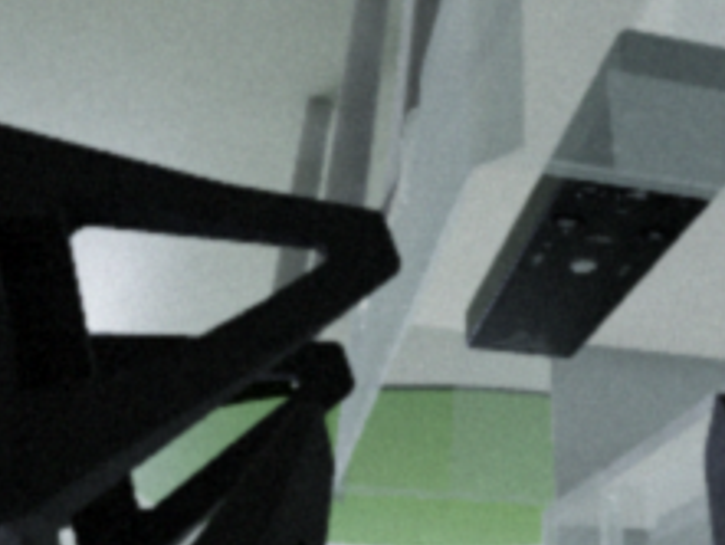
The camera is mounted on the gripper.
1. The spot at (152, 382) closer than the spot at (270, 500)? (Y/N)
N
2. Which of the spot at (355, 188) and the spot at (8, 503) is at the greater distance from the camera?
The spot at (355, 188)
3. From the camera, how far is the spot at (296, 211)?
6.9 inches
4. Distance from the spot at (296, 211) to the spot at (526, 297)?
4.1 inches
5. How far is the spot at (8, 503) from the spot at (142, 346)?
4.4 inches
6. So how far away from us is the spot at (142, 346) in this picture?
9.6 inches
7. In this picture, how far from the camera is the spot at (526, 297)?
10.0 inches
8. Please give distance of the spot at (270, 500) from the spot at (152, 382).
2.4 inches
